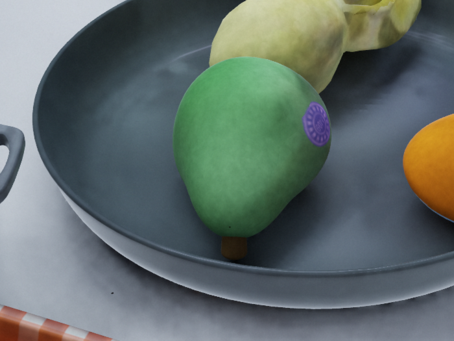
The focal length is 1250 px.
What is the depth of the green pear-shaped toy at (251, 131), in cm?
53.5
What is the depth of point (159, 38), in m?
0.63
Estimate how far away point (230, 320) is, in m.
0.49
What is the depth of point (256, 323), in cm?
48.7
